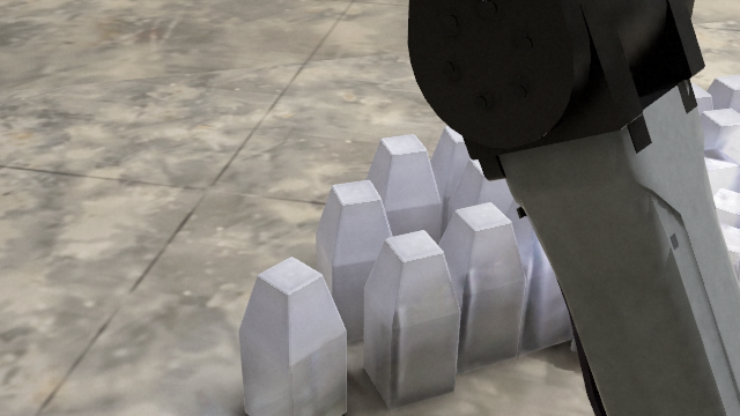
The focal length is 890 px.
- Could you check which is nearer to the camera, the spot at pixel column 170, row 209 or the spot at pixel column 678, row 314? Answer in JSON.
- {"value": "spot at pixel column 678, row 314"}
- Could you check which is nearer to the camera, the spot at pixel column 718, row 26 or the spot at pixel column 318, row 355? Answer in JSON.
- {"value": "spot at pixel column 318, row 355"}
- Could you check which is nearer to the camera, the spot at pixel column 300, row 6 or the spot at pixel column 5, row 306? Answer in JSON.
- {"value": "spot at pixel column 5, row 306"}
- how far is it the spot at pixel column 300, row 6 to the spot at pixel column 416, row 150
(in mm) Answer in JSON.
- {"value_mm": 743}
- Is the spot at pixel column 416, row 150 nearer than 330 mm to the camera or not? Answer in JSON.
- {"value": false}
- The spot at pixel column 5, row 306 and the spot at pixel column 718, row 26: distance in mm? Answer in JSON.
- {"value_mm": 1080}
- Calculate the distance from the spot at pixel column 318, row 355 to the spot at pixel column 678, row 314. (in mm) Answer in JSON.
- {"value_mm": 315}
